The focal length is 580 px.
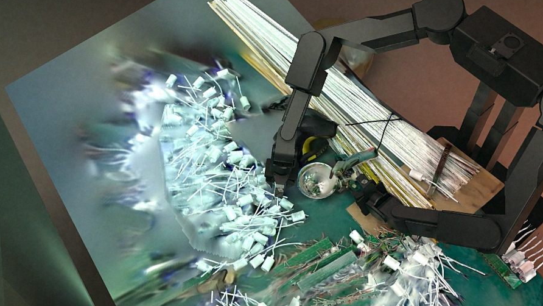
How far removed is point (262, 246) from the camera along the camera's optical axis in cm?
178.0

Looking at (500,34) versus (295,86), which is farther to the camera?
(295,86)

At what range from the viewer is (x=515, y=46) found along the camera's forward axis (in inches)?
56.64

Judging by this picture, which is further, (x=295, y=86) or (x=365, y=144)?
(x=365, y=144)

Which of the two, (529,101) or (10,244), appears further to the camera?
(10,244)

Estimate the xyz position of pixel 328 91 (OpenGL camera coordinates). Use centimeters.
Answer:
(20.4, 21.9, -208.4)

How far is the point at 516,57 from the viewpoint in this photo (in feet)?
4.66

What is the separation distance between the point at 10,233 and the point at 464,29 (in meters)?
1.50

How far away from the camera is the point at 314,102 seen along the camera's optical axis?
2046 mm

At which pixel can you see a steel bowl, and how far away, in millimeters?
(310, 186), 1900 millimeters

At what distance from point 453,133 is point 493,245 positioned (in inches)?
47.71

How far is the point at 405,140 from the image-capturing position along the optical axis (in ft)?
6.44

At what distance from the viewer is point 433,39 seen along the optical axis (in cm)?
159.5

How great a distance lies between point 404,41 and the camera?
159.1cm

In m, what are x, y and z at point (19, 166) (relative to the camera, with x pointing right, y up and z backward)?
(-0.866, -0.045, -2.011)

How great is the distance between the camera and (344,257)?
1688 mm

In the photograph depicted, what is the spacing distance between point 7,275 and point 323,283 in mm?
977

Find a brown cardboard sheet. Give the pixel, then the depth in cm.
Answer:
[484, 181], 185.4 cm

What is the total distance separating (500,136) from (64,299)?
1.43m
